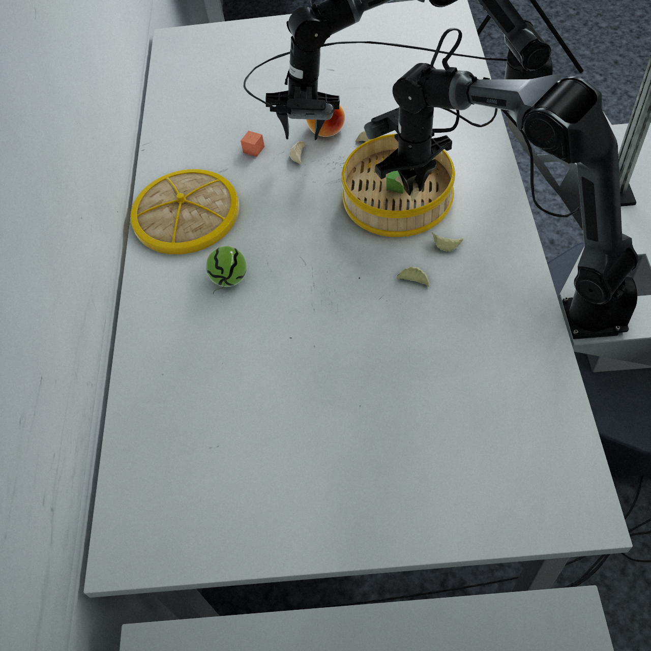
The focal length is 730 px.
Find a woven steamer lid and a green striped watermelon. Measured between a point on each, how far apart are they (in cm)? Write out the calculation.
Woven steamer lid: pixel (160, 208), depth ~ 144.6 cm
Green striped watermelon: pixel (232, 262), depth ~ 130.6 cm
Offset in the image plane ~ 19.9 cm
Depth offset = 144.6 - 130.6 = 14.0 cm
Straight-line distance = sqrt(offset in the image plane**2 + depth offset**2) = sqrt(19.9**2 + 14.0**2) = 24.3 cm
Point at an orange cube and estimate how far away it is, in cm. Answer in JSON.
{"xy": [253, 143], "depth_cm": 152.9}
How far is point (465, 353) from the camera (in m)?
1.237
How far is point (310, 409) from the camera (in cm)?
120.2
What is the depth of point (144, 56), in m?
1.784
